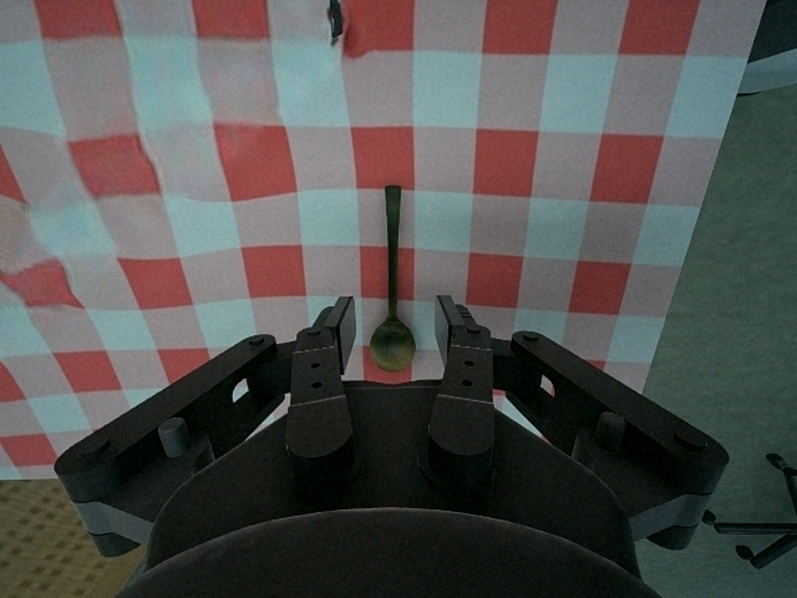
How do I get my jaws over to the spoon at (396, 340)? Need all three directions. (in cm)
Right: 0.1 centimetres, down: 5.5 centimetres, forward: 7.8 centimetres
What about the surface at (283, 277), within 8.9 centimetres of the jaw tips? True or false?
False
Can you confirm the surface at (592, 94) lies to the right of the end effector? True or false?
True
